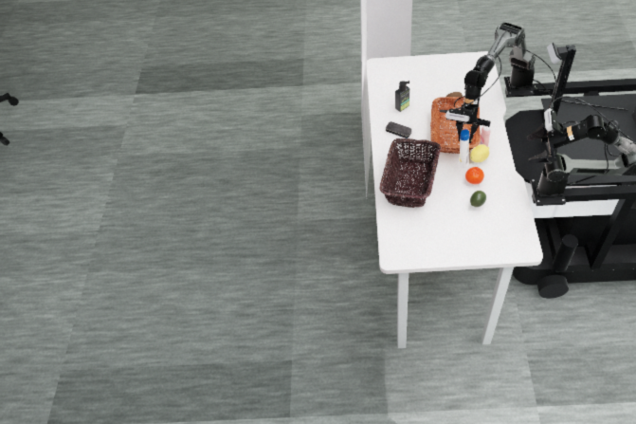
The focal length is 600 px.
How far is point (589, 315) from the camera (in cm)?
292.0
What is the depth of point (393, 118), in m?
2.664
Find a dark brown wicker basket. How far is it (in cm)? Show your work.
Position in the image: (394, 156)
Opposite edges: (384, 166), (433, 177)
Size in pixels = √((433 - 384)² + (177 - 166)²) = 50 px
Actual size ≈ 19.9 cm
Depth = focal length × actual size / size in pixels = 600 × 19.9 / 50 = 238.8 cm
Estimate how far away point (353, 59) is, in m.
4.056
